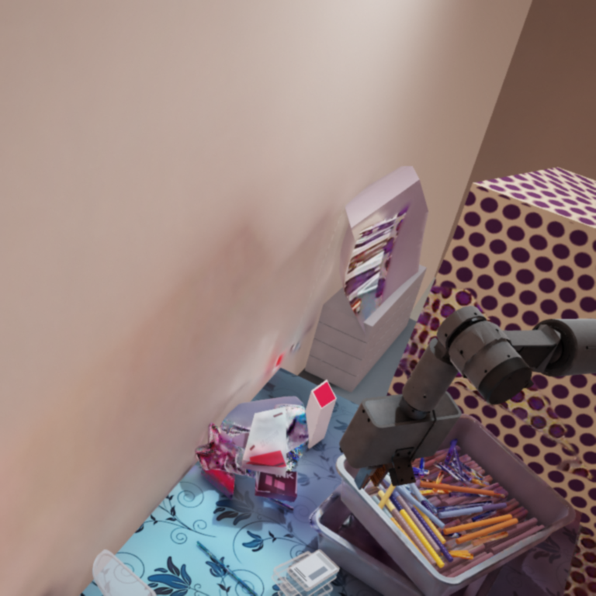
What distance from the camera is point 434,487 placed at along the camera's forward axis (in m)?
1.242

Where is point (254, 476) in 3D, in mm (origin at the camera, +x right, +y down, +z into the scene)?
(-73, 299, 1335)

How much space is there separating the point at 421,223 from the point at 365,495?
0.865 metres

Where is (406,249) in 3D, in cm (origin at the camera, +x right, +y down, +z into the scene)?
(25.3, -11.3, 186.4)

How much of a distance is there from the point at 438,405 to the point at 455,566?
0.275 meters

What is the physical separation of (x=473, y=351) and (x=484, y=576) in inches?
18.69

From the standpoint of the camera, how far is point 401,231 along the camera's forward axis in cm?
177.9

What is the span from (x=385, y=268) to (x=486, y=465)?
1.954 ft

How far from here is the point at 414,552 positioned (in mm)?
1072

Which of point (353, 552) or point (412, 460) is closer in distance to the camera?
point (412, 460)

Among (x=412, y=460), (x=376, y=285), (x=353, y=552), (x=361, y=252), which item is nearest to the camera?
(x=412, y=460)

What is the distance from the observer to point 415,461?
4.259 ft

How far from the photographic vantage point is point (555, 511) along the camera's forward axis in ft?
4.024

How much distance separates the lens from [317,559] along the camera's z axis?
113.4 cm

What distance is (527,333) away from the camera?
94.0cm

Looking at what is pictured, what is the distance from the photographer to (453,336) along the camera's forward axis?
901 mm

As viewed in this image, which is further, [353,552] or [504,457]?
[504,457]
